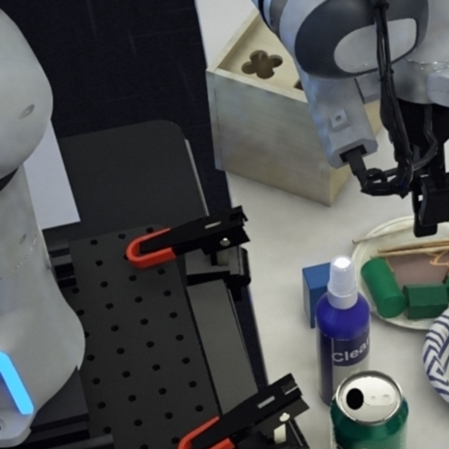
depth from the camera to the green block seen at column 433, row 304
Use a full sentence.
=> From the viewpoint of this photo, the green block seen at column 433, row 304 is 1.45 metres away.
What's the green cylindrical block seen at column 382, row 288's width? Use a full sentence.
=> From the image, the width of the green cylindrical block seen at column 382, row 288 is estimated at 0.03 metres.
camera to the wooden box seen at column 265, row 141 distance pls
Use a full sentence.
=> Measured from the camera, the wooden box seen at column 265, row 141 is 1.54 metres away.
